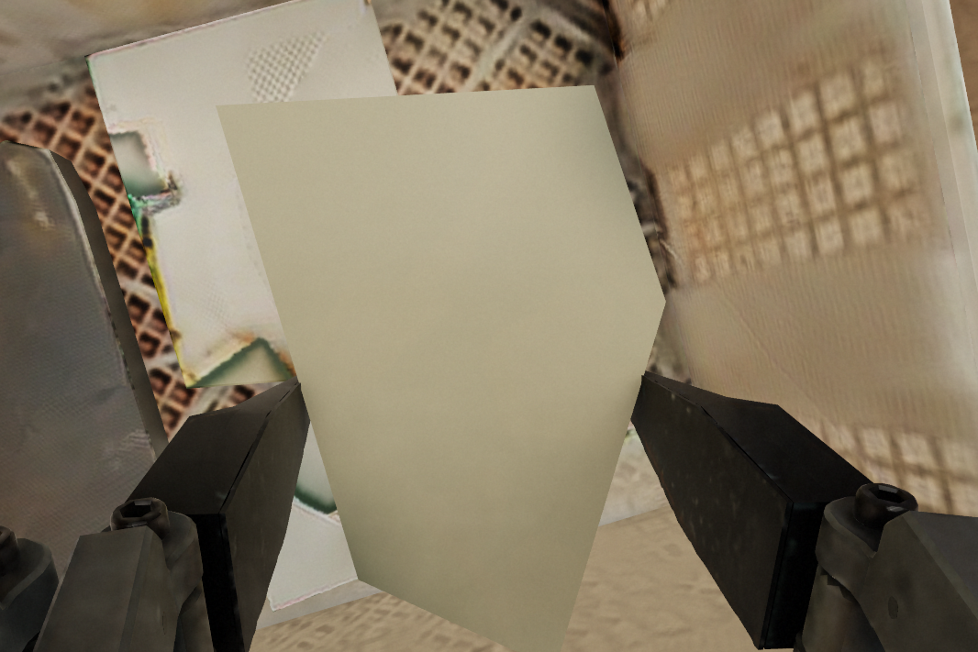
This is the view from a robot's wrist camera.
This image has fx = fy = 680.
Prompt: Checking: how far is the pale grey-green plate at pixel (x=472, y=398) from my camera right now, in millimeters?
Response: Approx. 122 mm.

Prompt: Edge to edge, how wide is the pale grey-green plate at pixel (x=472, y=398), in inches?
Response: Approx. 2.6 in.

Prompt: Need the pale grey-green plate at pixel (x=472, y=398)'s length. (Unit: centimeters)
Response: Approx. 10.1 cm.

